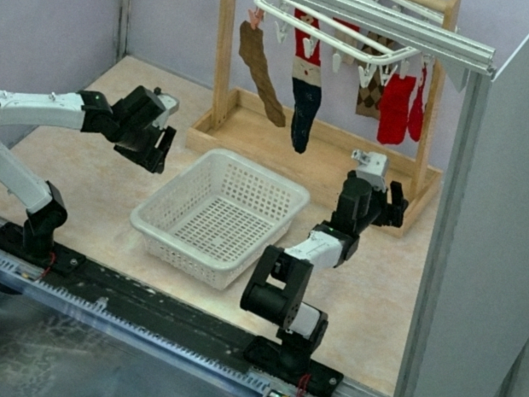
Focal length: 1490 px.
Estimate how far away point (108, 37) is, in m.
3.771
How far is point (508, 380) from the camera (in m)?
3.759
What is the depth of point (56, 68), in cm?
358.6
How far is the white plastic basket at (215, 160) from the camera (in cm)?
339.3
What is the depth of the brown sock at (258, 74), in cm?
317.7
